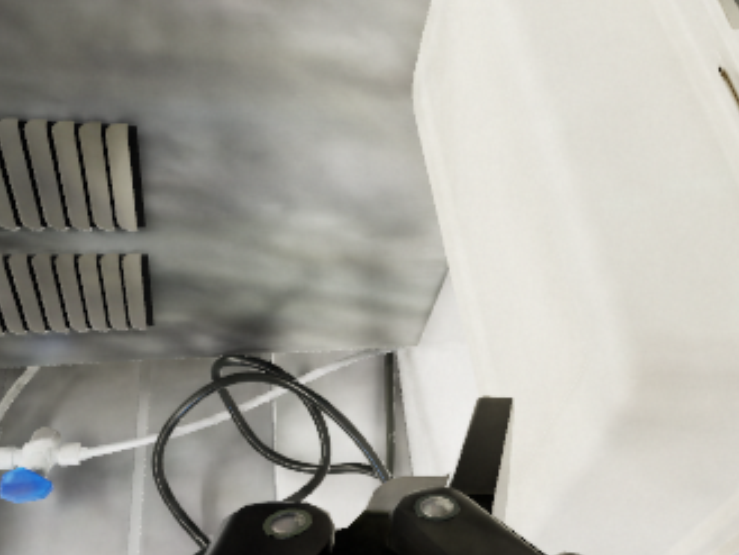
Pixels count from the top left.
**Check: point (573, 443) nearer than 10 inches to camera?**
yes

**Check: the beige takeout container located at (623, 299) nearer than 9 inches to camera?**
yes

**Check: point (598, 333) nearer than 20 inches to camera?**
yes

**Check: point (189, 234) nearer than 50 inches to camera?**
yes

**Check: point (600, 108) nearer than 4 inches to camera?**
no

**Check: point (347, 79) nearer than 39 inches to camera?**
yes

